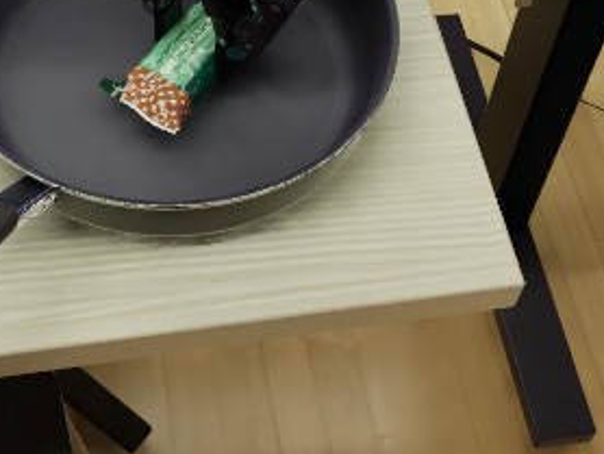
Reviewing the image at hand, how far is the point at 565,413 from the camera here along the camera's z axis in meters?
1.328

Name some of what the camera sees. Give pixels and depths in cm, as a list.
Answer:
- green snack packet (168, 77): 70.7 cm

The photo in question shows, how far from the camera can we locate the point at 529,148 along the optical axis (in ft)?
4.253

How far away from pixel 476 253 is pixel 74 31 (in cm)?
29.3

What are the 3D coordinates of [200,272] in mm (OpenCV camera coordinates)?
(-58, 26, 678)

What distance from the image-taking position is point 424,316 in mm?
702

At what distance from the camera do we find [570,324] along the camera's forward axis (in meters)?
1.499

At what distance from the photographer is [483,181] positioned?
728 mm

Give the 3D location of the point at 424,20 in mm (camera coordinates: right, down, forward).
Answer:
(82, -139, 795)

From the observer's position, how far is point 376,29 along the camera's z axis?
73.8 cm

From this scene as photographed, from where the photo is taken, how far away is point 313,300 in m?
0.675

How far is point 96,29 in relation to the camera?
76.3cm
